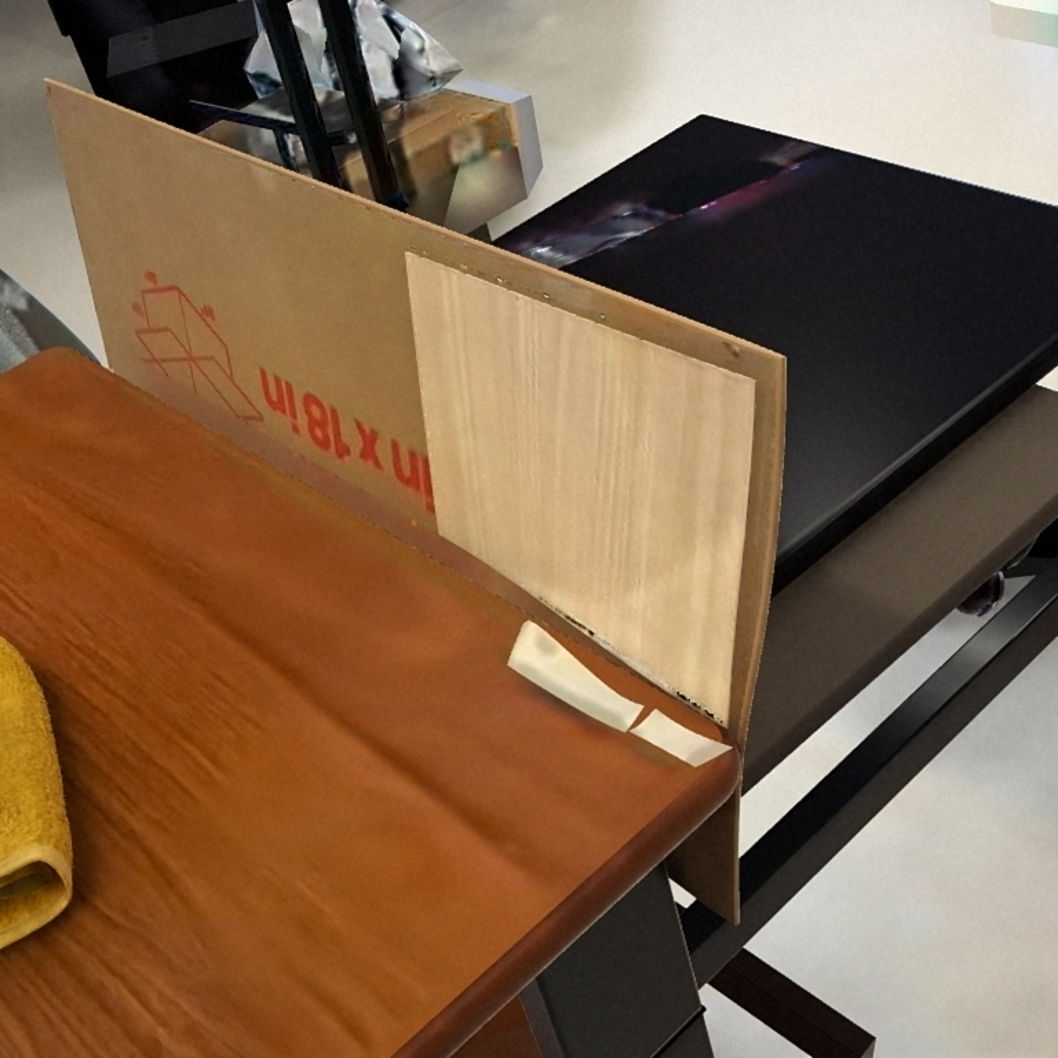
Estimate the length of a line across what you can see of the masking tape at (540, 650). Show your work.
Real span ~ 1.7 cm
Edges: (560, 699), (583, 665)
Span in pixels = sqrt((583 - 560)**2 + (699 - 665)**2) = 41 px
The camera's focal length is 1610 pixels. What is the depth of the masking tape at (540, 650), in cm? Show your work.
Depth = focal length * real span / span in pixels = 1610 * 1.7 / 41 = 66.8 cm
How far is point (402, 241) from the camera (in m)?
0.732
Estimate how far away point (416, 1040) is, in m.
0.574
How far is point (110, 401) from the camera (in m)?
0.969
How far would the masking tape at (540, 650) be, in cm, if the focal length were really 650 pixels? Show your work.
Depth = focal length * real span / span in pixels = 650 * 1.7 / 41 = 27.0 cm
